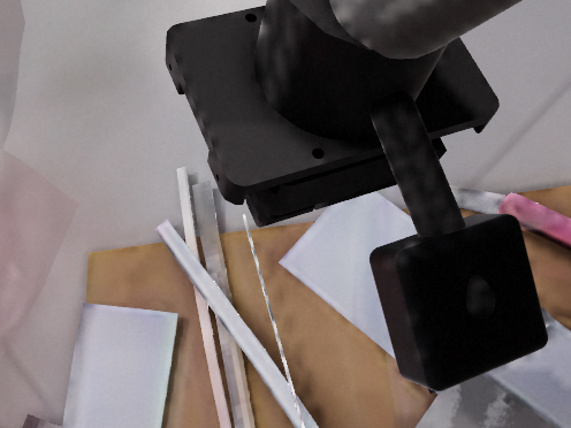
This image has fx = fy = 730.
[request] Where along the depth axis is the surface at (282, 209), counting from the camera? In cm, please.
[reply] 24.7
[request] For my depth test, please say which of the surface at (307, 98) and the long narrow strip seen at (246, 343) is the farther object.
[reply] long narrow strip seen at (246, 343)
[request] The surface at (219, 117) and the long thin strip seen at (207, 344): which one is nearer to the camera?
[reply] surface at (219, 117)
[request] Is distance camera to the pink utility knife seen at (525, 209) smaller than 53 cm? Yes or no?
[reply] Yes
[request] How far away from the viewer does the surface at (404, 144) sit? In cm, please.
[reply] 21.3
[request] Depth-wise, the surface at (202, 214) or the surface at (522, 371): which comes first?
[reply] surface at (522, 371)
[request] please estimate depth for the surface at (358, 128)
In cm, please.
[reply] 23.0
